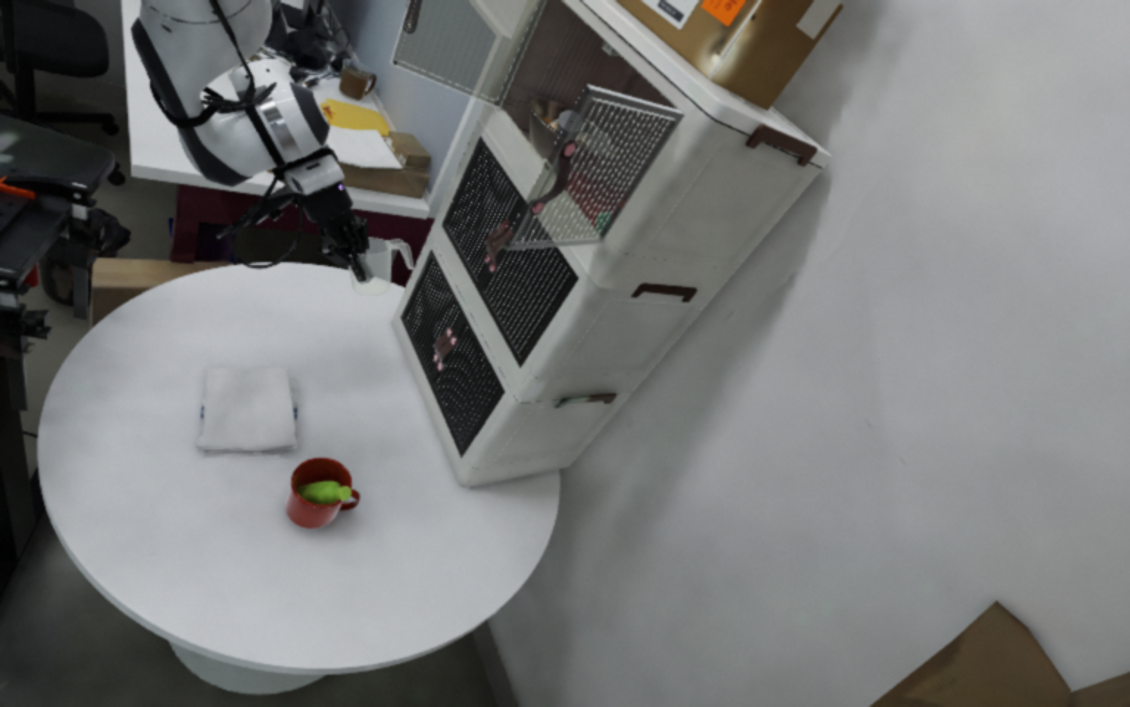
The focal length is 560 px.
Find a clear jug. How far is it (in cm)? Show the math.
Pixel: (374, 264)
Edge pixels: (381, 238), (381, 294)
Size in pixels = 294 − 238 = 56 px
True size ≈ 10.6 cm
Distance = focal length × true size / size in pixels = 560 × 10.6 / 56 = 106.0 cm
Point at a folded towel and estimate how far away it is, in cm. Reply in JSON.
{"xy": [244, 398], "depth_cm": 98.4}
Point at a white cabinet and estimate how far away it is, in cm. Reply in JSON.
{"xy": [495, 364], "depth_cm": 99.9}
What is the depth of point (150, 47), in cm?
54.9
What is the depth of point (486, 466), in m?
1.077
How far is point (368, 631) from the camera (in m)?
0.840
